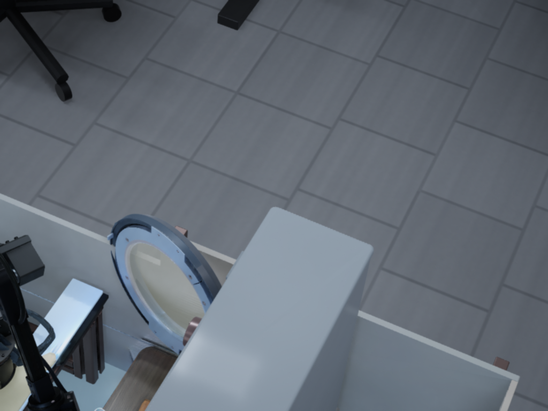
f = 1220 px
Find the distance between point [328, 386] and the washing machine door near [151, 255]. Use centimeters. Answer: Approximately 33 cm.
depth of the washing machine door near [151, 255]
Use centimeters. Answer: About 175 cm.
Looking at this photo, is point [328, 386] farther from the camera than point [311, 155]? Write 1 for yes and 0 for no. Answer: 0
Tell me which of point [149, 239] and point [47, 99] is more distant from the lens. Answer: Point [47, 99] is further.
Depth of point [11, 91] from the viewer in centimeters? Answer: The camera is 351 cm from point [11, 91].
